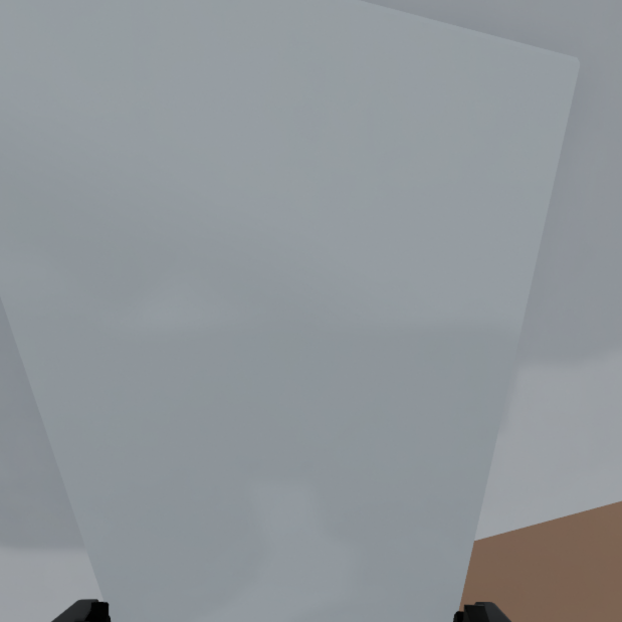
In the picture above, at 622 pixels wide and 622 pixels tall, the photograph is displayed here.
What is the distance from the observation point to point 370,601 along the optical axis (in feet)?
0.38

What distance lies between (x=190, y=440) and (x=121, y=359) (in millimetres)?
14

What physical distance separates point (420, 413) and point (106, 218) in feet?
0.13

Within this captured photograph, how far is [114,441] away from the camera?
9.3 centimetres

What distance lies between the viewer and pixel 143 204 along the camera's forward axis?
2.82 inches

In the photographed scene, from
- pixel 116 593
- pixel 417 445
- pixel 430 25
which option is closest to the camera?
pixel 430 25

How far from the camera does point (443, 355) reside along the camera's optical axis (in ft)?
0.28

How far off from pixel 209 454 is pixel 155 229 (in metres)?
0.03

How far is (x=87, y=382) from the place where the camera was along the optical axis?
3.41 inches

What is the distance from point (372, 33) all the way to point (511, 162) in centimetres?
1.6

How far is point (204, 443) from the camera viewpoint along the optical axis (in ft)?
0.31

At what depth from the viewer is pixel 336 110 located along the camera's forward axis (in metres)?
0.07

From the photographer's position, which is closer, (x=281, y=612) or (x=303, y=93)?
(x=303, y=93)

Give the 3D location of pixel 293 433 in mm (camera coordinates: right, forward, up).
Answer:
(-2, 92, -13)

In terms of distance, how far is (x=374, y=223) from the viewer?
7.3 centimetres

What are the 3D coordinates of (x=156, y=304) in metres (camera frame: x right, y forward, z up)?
(-0.014, 0.079, 0.001)

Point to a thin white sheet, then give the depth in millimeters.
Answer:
(244, 426), 92 millimeters

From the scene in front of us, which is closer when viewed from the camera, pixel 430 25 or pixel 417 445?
pixel 430 25
